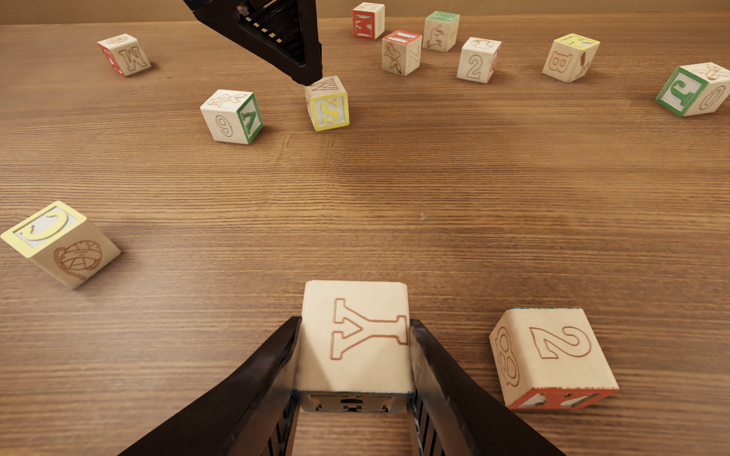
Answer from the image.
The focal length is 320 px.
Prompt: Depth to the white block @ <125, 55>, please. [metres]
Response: about 0.336 metres

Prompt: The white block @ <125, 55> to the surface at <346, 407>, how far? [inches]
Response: about 16.3 inches

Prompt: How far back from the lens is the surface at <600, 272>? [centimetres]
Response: about 17.3 centimetres

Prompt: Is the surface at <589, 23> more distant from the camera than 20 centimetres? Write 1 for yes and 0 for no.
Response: 1

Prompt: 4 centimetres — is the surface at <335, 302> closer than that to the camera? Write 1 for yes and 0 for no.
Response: 0

